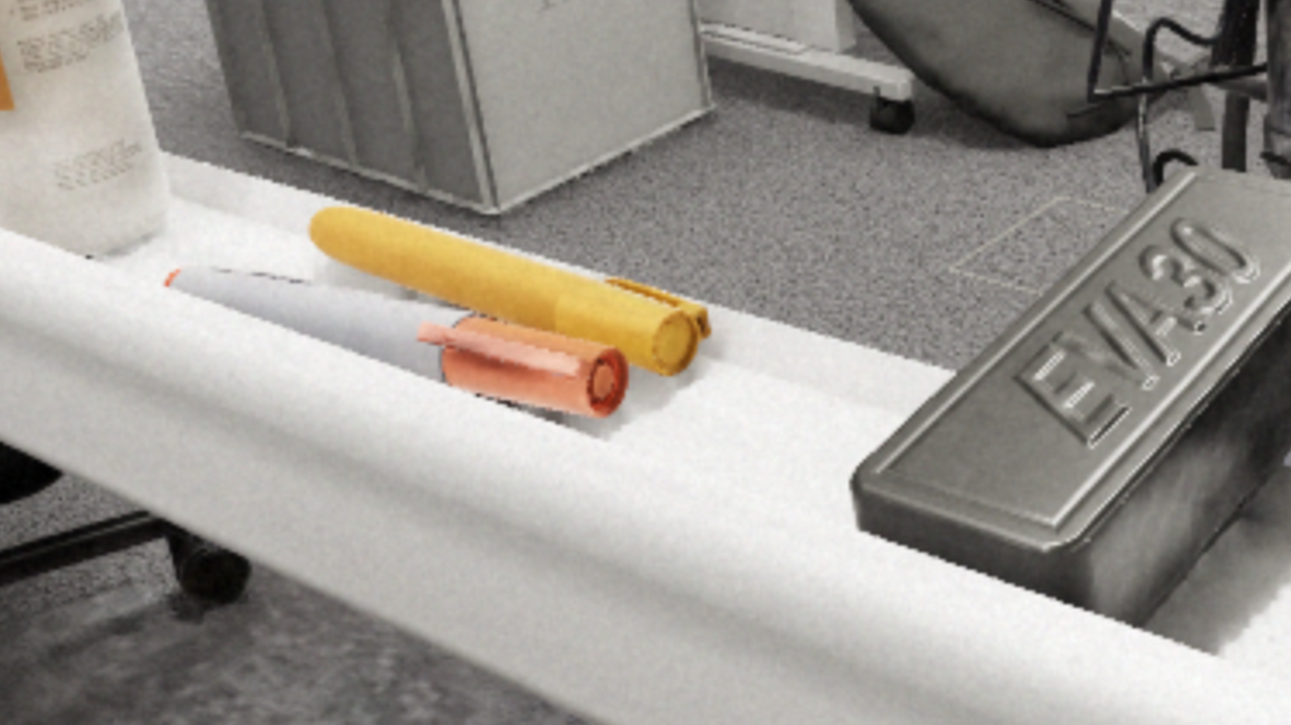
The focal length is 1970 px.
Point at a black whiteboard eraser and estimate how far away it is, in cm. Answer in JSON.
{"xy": [1254, 281], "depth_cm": 38.5}
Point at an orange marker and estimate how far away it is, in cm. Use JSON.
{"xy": [443, 271], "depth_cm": 49.2}
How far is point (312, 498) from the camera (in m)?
0.420
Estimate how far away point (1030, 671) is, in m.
0.305
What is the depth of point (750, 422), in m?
0.432
